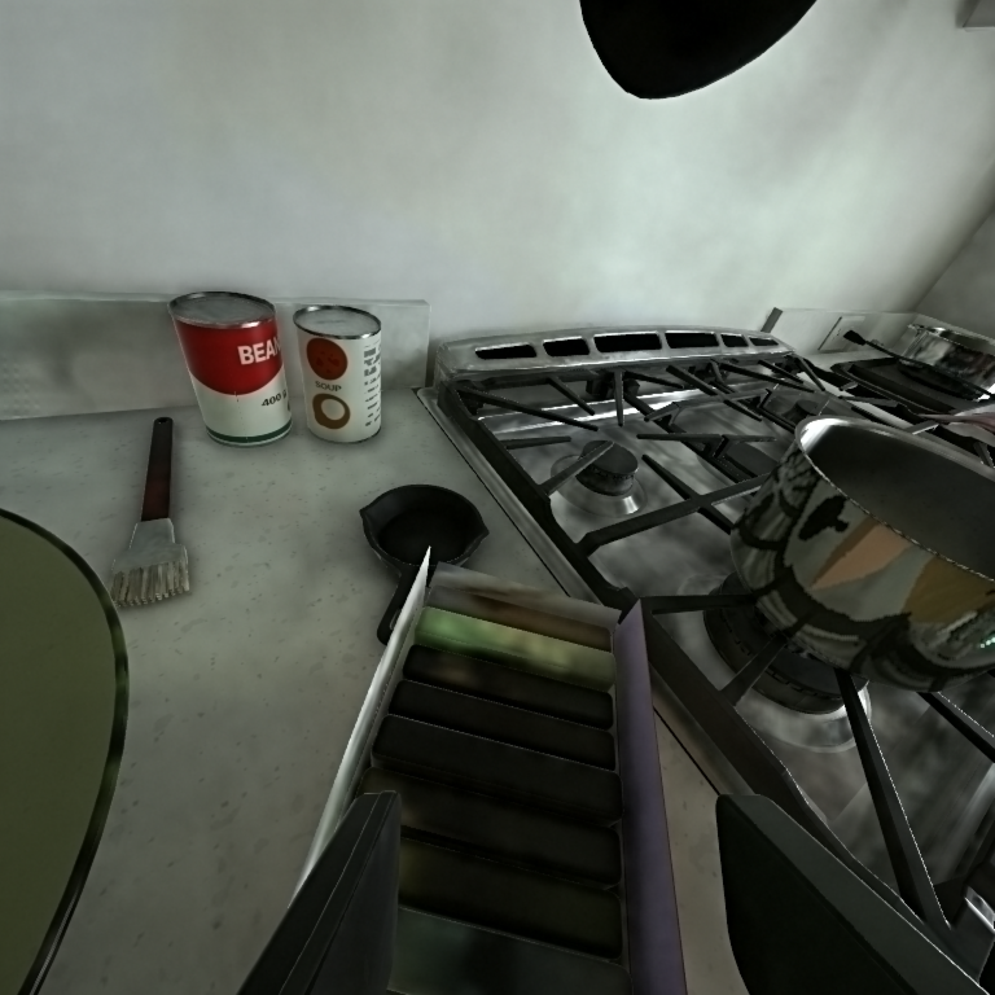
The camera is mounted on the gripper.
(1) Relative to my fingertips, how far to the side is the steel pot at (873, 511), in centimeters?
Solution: right by 29.9
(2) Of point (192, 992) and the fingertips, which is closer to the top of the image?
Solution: the fingertips
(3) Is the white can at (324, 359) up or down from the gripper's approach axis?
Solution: up
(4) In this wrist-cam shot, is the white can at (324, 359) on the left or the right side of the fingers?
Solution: left
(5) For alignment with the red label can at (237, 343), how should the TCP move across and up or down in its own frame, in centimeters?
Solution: left by 21.7, up by 20.8
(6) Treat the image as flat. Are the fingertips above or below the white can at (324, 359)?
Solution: below
